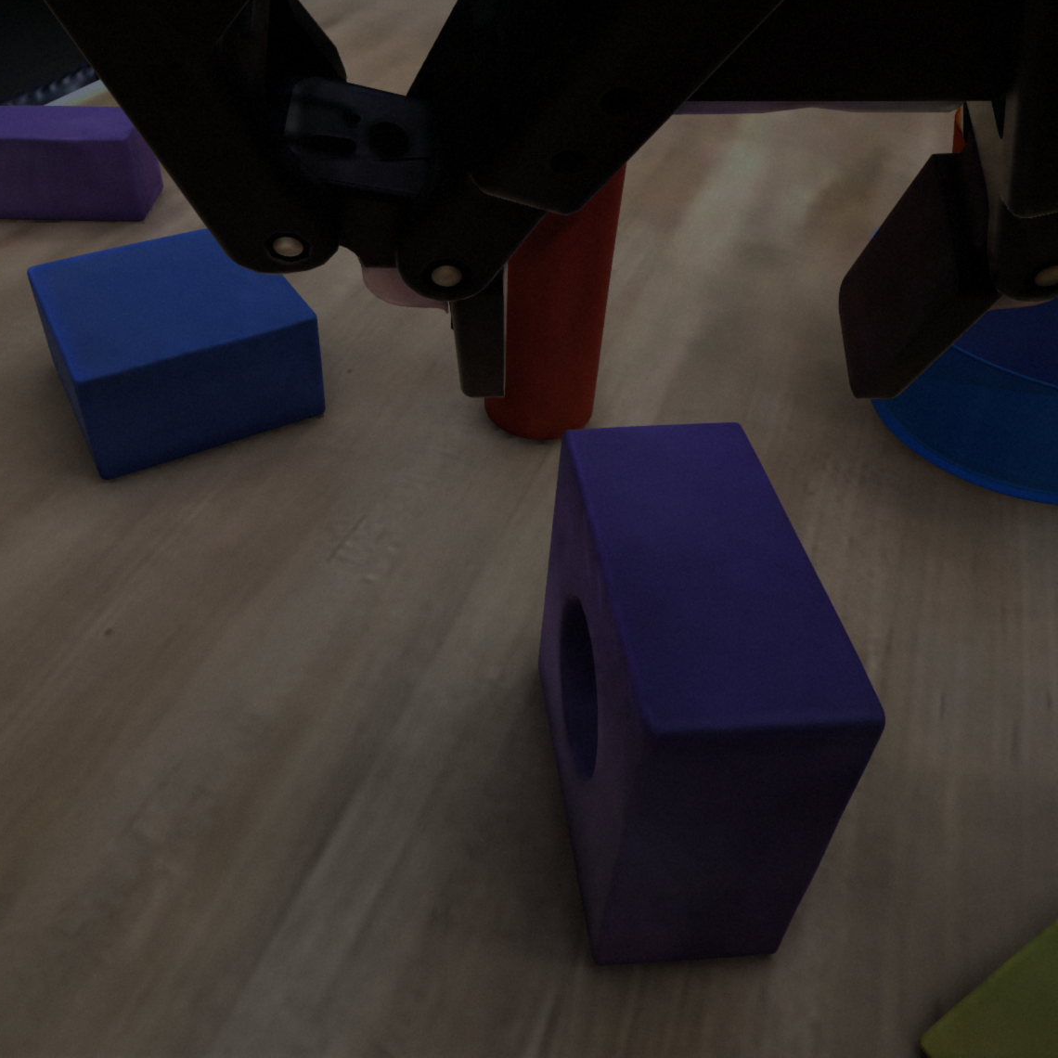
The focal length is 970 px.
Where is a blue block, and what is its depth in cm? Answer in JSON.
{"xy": [208, 358], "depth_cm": 29.2}
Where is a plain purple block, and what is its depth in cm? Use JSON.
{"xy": [94, 177], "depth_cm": 42.0}
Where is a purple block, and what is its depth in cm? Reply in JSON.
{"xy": [708, 615], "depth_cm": 16.0}
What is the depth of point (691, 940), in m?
0.186
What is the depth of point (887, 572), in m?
0.277
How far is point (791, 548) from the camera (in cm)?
17.2
